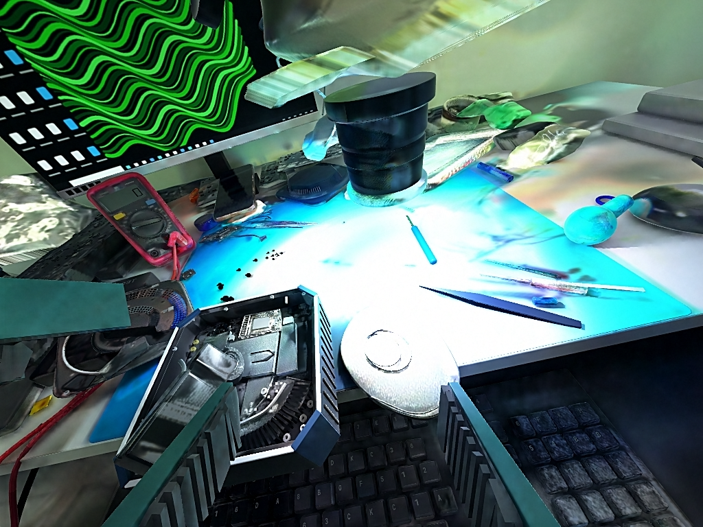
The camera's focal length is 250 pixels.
Find the real distance, not the image one, between the turquoise blower bulb @ (577, 223) and the dark tweezers @ (495, 304). (Unit: mm) Return JSON.
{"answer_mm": 120}
hey which is further back, the turquoise blower bulb @ (577, 223) or the round disc @ (406, 385)
Return JSON.
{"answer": "turquoise blower bulb"}
Tell me the distance between the red multimeter @ (150, 240) and the point at (79, 427). (Unit: mm) Return JSON.
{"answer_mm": 231}
Need depth of the round grey fan assembly @ (73, 381) from the camera. (Unit: mm) Return JSON.
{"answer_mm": 216}
From the camera, how far is the red multimeter @ (150, 240) (mm)? Return JSON.
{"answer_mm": 354}
